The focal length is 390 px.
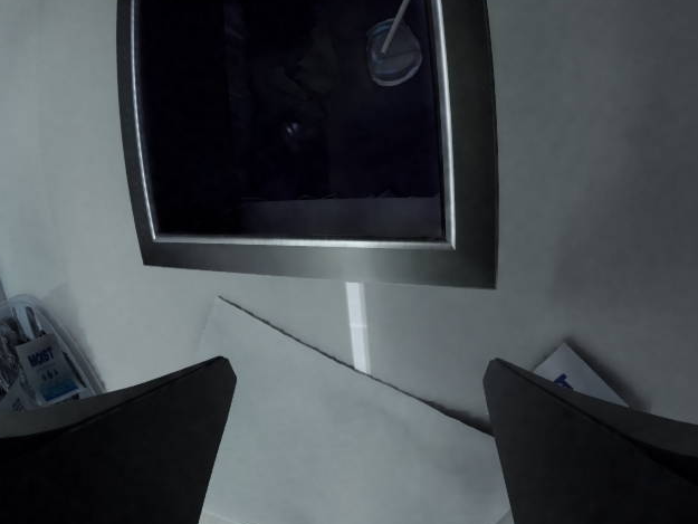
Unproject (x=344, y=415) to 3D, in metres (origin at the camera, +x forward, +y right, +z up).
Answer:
(0.176, -0.003, -0.073)

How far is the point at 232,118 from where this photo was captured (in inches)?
20.41

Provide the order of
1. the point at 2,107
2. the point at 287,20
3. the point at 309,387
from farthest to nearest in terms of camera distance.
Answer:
the point at 287,20, the point at 2,107, the point at 309,387

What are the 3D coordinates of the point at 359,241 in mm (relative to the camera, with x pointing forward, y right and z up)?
(147, 4, 8)

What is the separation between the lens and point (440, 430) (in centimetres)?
15.7

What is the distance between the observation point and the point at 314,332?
0.562ft

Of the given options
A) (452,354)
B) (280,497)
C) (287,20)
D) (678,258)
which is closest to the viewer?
(678,258)

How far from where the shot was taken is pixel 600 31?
91 millimetres

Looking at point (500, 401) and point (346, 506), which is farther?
point (346, 506)

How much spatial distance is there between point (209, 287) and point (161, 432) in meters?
0.127

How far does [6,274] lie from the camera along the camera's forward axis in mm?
335

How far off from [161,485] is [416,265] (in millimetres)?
110

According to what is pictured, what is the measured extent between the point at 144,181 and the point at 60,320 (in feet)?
0.702

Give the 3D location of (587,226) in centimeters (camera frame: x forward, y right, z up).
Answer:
(11.4, 8.1, 1.2)

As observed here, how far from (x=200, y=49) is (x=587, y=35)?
21.2 cm

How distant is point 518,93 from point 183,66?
18.6cm

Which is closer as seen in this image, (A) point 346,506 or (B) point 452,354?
(B) point 452,354

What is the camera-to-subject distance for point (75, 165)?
20.9 centimetres

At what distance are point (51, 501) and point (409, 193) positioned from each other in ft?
1.619

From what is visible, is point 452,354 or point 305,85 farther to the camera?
point 305,85

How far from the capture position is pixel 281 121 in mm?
546

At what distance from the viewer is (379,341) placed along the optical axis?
0.525 ft

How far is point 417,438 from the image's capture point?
0.163 metres
